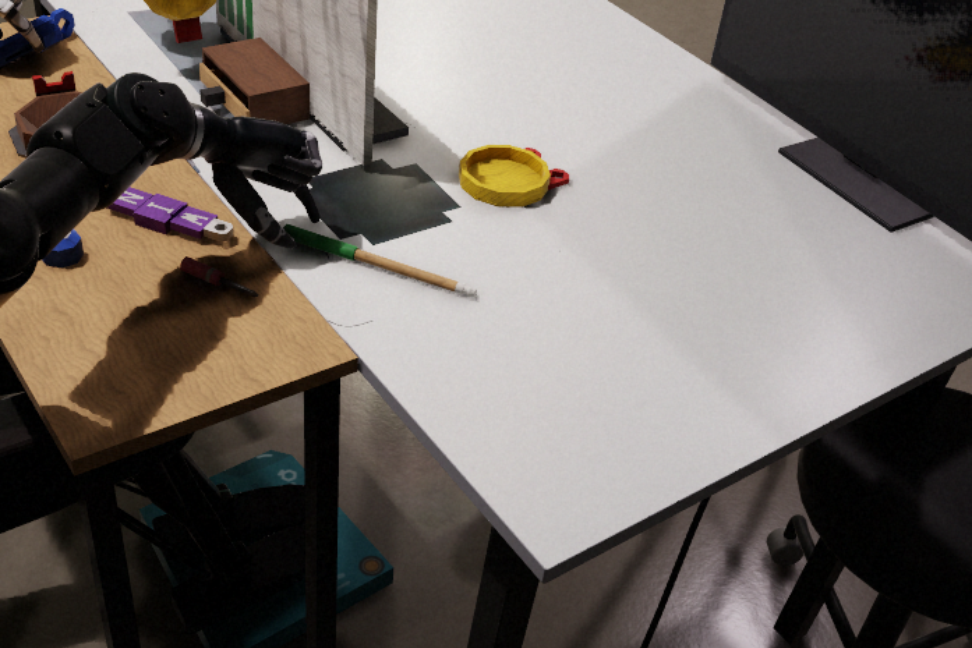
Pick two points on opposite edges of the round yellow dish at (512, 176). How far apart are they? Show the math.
True size ≈ 13.5 cm
Edges: (459, 176), (568, 176)
Size in the image = 568 - 459 = 109 px
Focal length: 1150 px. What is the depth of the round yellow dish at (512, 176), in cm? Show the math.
Distance from the camera = focal length * true size / size in the image = 1150 * 13.5 / 109 = 142.4 cm
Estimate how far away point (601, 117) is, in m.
1.508
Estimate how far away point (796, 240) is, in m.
1.338
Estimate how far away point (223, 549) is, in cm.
163.5
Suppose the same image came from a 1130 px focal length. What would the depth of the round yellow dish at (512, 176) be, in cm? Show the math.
Distance from the camera = focal length * true size / size in the image = 1130 * 13.5 / 109 = 140.0 cm
